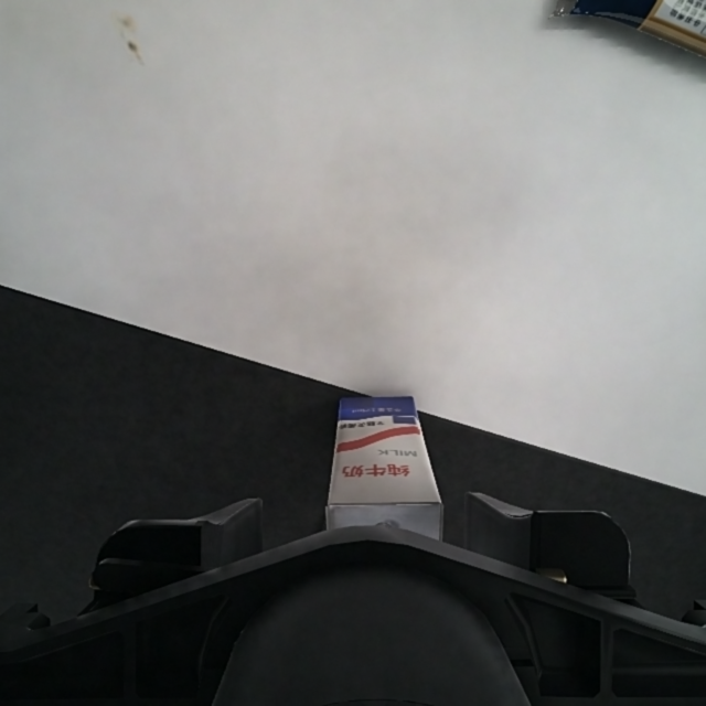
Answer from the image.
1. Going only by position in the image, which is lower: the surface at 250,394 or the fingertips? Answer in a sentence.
In the image, the fingertips appear lower than the surface at 250,394.
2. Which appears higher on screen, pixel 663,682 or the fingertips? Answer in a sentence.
The fingertips are higher in the image.
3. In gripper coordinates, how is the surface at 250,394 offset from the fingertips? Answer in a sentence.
Reaching the surface at 250,394 means the fingers travel 6.1 centimeters left, 3.9 centimeters up and 8.5 centimeters forward.
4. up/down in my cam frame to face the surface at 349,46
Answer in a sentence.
In the wrist camera image, pointing straight at the surface at 349,46 requires the gripper to move up.
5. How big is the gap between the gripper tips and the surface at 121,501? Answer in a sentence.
From the fingertips, the distance to the surface at 121,501 comes to 18.3 centimeters.
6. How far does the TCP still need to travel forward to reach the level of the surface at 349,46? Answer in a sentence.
The axial distance from the jaws to the surface at 349,46 is 4.1 centimeters.
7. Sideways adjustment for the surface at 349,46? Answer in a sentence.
The side offset from the fingertips to the surface at 349,46 works out to 0.5 centimeters left.
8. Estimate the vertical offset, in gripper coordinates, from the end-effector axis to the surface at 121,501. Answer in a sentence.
The up/down move of the end effector in its own frame that lines it up with the surface at 121,501 is 3.0 centimeters down.
